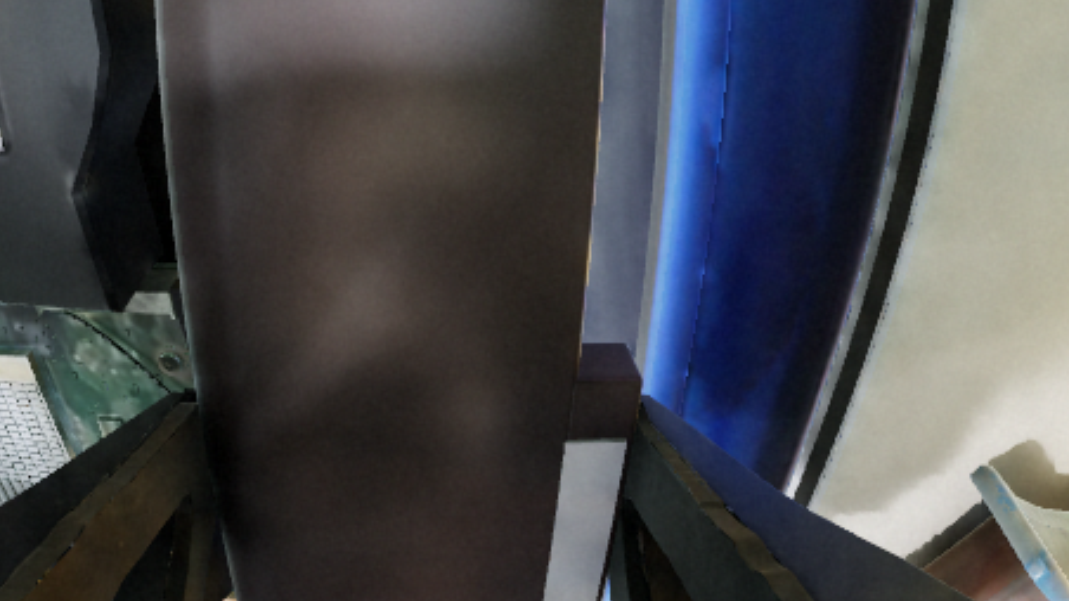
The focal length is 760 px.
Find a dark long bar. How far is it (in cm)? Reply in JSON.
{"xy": [303, 207], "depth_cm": 7.3}
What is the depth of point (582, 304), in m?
0.08
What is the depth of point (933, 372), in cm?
9.3
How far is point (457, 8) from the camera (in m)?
0.07
